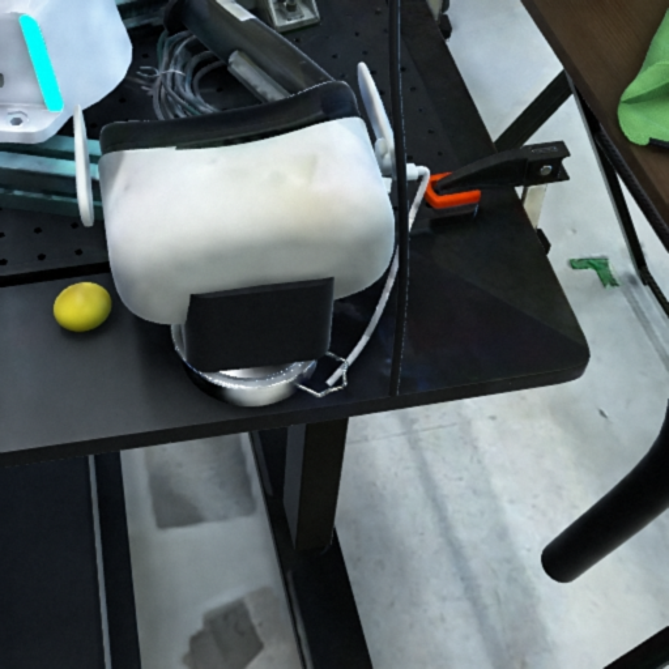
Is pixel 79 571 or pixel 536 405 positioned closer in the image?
pixel 79 571

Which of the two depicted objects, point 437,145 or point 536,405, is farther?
point 536,405

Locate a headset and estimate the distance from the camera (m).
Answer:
[288, 237], 0.627 m

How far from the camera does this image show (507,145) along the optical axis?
59.18 inches

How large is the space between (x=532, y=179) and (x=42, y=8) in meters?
0.360

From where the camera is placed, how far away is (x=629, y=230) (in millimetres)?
1656

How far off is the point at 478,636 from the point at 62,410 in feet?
2.759

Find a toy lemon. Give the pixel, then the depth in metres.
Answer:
(69, 306), 0.728 metres

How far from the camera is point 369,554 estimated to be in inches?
57.78

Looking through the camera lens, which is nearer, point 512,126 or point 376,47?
point 376,47

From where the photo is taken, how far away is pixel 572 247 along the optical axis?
182.4cm

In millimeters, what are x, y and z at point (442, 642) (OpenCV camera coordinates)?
(132, 377, 1397)

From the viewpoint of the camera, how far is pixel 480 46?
213.9 centimetres

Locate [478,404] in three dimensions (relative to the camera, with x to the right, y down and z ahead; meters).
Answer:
(0.206, 0.100, 1.623)

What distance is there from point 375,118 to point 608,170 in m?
0.920

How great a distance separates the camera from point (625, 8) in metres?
1.030

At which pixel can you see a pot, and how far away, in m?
(258, 380), 0.698 m

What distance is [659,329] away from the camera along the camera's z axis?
5.657ft

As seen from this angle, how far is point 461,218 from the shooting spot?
2.728 feet

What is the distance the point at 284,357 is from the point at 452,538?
85.0 cm
